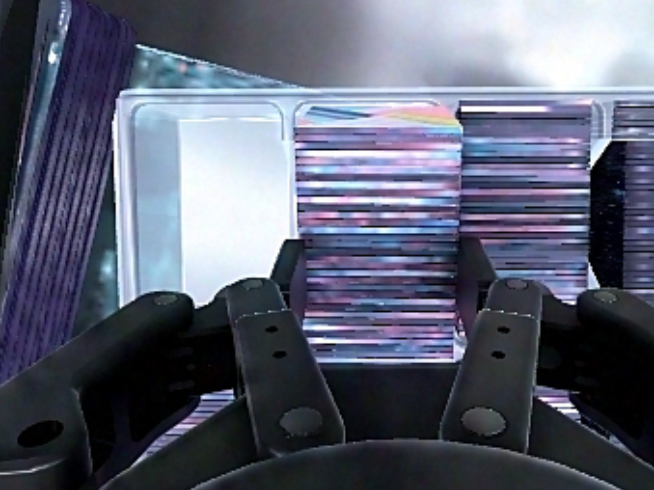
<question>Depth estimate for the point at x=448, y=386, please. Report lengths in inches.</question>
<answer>4.0 in.</answer>
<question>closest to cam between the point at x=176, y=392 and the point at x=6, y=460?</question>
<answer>the point at x=6, y=460</answer>
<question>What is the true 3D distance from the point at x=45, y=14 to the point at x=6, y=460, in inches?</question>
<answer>Around 6.0 in.</answer>
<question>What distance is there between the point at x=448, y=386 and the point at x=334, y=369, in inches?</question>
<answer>I'd say 0.8 in.</answer>
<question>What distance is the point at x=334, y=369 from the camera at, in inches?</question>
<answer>Roughly 4.2 in.</answer>
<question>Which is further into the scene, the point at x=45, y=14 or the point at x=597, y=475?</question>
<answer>The point at x=45, y=14 is the farther one.</answer>
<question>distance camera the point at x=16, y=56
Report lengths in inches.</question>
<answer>3.1 in or so.</answer>
